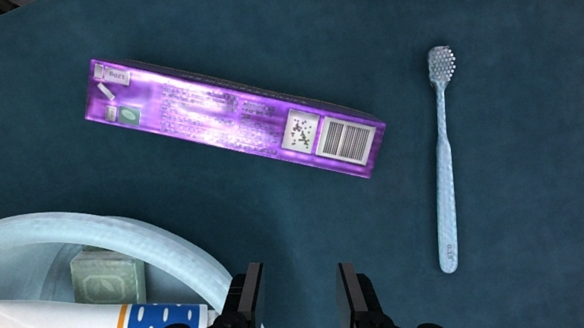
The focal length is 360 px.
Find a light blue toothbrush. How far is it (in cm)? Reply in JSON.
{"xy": [436, 67], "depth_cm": 25.5}
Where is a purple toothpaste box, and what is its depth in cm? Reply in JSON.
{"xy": [204, 111], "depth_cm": 22.4}
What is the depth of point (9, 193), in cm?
29.3
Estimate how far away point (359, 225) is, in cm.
29.9
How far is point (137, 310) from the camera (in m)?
0.27
